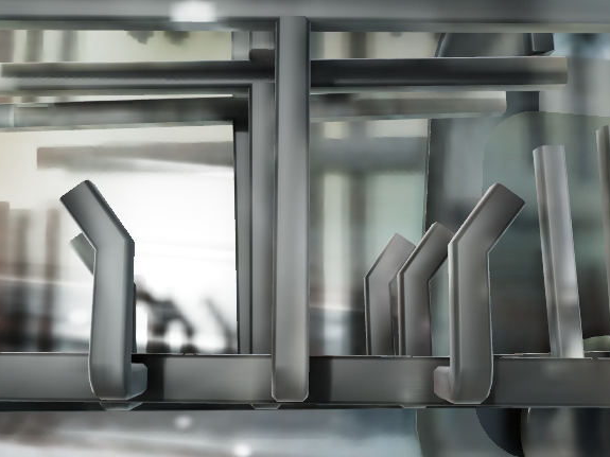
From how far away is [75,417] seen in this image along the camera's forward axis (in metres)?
0.299

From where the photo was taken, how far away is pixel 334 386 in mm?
215

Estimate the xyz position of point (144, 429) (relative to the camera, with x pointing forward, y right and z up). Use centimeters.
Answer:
(29.9, -7.1, -8.9)

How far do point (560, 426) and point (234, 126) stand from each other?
10.14 inches

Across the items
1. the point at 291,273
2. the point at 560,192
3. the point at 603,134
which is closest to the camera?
the point at 291,273

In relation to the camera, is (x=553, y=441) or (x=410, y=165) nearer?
(x=410, y=165)

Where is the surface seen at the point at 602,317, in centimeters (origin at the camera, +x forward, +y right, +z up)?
(42.6, 18.3, -5.5)

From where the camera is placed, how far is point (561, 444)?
0.387m

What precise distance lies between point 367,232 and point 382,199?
17mm

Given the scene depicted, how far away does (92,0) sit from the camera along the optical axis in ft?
0.655

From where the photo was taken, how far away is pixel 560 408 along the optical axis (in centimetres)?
39.1

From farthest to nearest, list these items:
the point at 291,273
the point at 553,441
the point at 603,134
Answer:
the point at 553,441, the point at 603,134, the point at 291,273

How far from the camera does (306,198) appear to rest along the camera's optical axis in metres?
0.193

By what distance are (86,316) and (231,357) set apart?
0.389ft

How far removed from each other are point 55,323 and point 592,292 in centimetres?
31.6

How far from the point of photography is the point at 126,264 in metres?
0.189

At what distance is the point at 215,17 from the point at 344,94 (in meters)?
0.087

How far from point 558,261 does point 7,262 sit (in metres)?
0.239

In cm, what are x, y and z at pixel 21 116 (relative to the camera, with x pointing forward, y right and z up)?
(27.2, -11.4, 4.5)

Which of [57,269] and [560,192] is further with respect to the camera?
[57,269]

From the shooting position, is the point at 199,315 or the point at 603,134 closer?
the point at 603,134

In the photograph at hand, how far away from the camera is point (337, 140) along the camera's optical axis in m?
0.325

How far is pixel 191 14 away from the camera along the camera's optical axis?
7.86 inches
